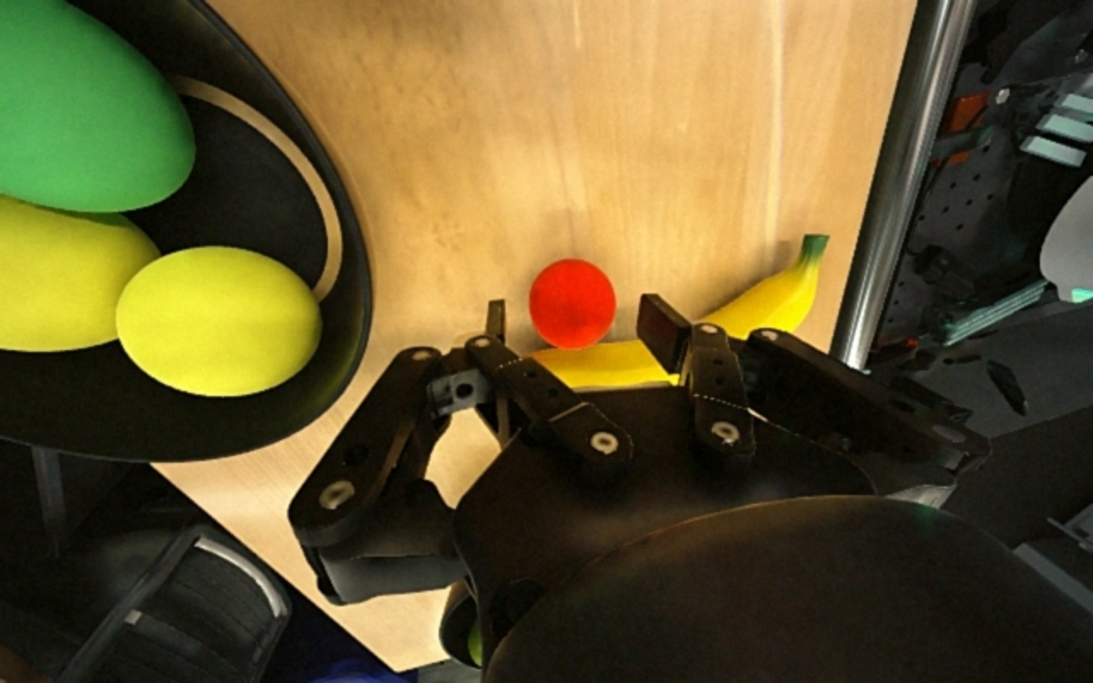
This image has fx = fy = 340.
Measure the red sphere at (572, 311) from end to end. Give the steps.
Real size ~ 4.4 cm
Edge pixels: (572, 258), (572, 350)
Apparent size = 350 - 258 = 92 px
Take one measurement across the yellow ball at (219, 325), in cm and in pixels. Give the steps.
Real size ~ 5.7 cm
Edge pixels: (219, 245), (219, 395)
Apparent size = 395 - 245 = 150 px
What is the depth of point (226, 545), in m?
0.871
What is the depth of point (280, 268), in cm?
13.9
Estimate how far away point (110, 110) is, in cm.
9.6
